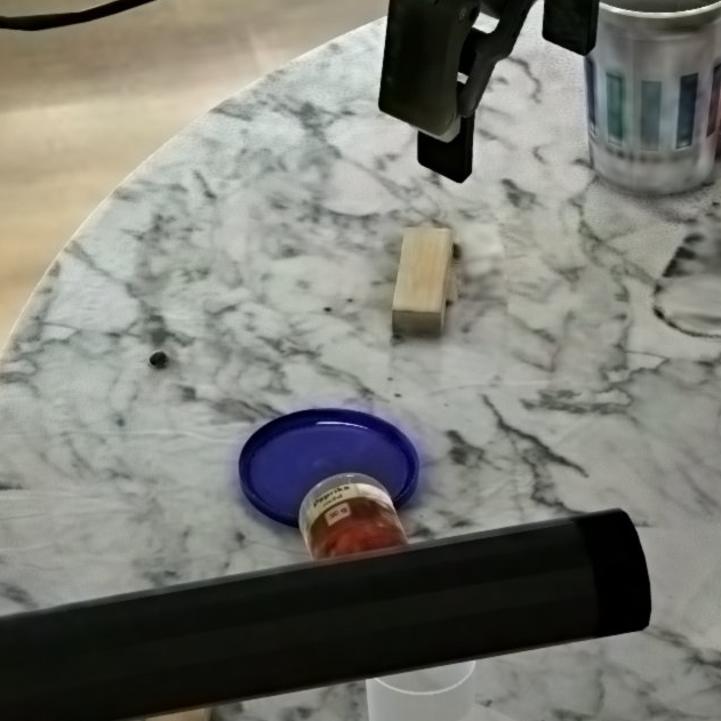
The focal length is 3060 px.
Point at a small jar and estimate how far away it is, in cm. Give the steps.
Position in the image: (335, 515)
Edge pixels: (299, 523), (391, 503)
Apparent size = sqrt((391 - 299)^2 + (523 - 503)^2) = 94 px
Actual size: about 4.4 cm
Depth = focal length * actual size / apparent size = 3060 * 4.4 / 94 = 143.2 cm
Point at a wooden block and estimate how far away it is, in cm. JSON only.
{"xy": [407, 311], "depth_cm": 157.2}
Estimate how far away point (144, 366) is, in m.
1.576
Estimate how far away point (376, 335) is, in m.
1.582
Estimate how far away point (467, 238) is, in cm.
164.9
